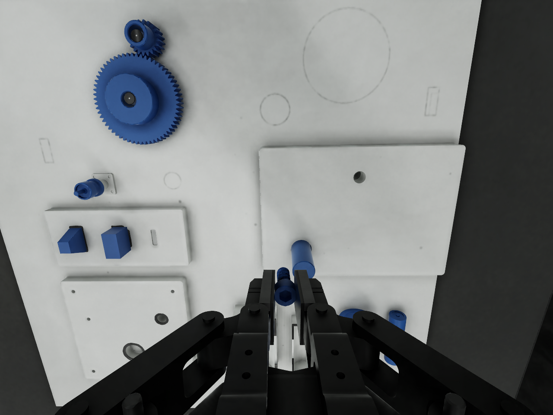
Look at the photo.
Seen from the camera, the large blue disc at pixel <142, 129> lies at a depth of 21.0 centimetres.
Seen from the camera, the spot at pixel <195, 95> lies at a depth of 21.2 centimetres.
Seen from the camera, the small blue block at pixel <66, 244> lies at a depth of 22.1 centimetres.
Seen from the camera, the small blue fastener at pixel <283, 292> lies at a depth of 15.9 centimetres.
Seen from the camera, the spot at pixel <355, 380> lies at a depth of 7.9 centimetres.
